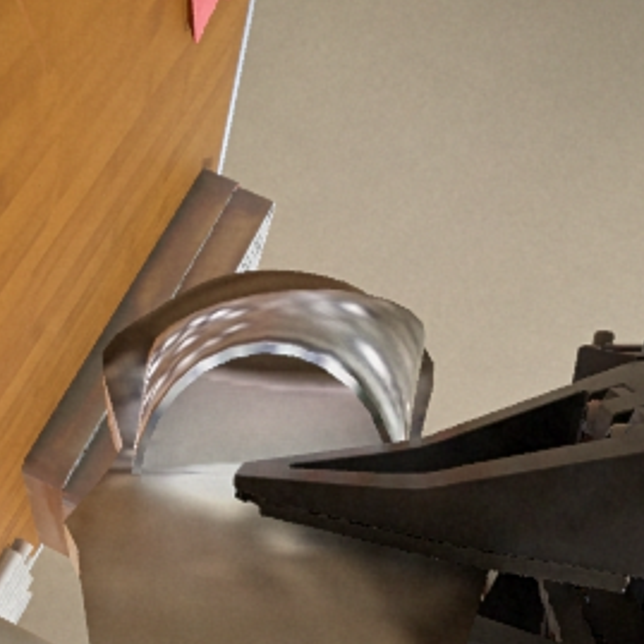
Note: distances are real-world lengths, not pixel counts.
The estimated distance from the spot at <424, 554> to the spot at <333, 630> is three centimetres.
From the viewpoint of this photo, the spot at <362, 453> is fifteen centimetres away.
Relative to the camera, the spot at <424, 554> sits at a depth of twelve centimetres.
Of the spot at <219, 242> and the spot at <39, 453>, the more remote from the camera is the spot at <219, 242>.
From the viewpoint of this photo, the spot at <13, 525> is fifty-four centimetres away.
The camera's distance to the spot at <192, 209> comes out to sixty-six centimetres.
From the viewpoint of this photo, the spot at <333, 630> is nine centimetres away.
